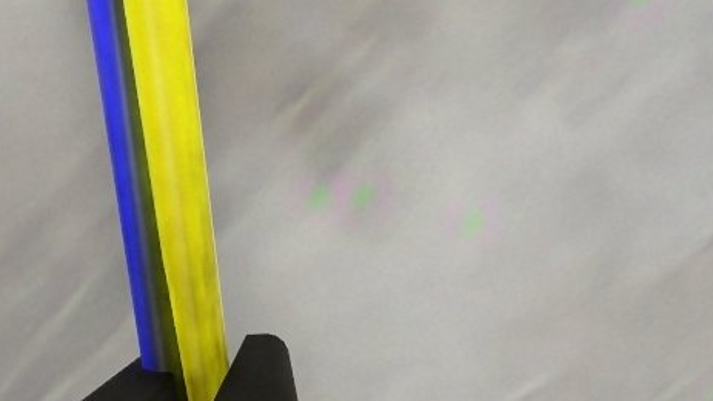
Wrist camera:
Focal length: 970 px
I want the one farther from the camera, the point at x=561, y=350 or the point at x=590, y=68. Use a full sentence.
Of the pair the point at x=561, y=350 and the point at x=590, y=68, the one farther out is the point at x=561, y=350.
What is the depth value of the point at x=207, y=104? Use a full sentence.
The camera is separated from the point at x=207, y=104 by 4.4 inches.
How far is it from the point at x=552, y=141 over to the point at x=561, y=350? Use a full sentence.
The real-world distance between the point at x=552, y=141 and the point at x=561, y=350 is approximately 1.3 inches.
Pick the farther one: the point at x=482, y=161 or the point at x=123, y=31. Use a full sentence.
Depth comparison of the point at x=482, y=161 and the point at x=123, y=31: the farther is the point at x=482, y=161.
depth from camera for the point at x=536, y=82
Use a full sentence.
Relative to the camera, the point at x=536, y=82 sits at a depth of 4.5 inches.
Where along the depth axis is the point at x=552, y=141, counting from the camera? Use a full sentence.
The point at x=552, y=141 sits 4.7 inches from the camera.
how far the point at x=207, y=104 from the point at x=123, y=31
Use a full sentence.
In the real scene, the point at x=207, y=104 and the point at x=123, y=31 are separated by 1.9 inches, point to point.
